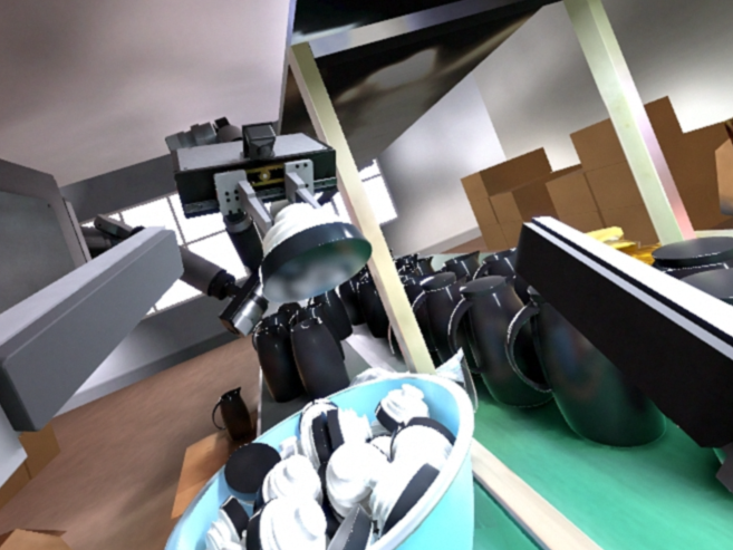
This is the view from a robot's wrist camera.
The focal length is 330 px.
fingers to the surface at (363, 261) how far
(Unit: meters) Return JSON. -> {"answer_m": 0.149}
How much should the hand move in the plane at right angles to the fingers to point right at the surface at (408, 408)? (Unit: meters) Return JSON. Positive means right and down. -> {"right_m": 0.099, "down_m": 0.343}
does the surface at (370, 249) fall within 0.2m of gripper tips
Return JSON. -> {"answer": true}
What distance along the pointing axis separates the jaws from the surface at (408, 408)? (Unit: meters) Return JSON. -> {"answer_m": 0.249}
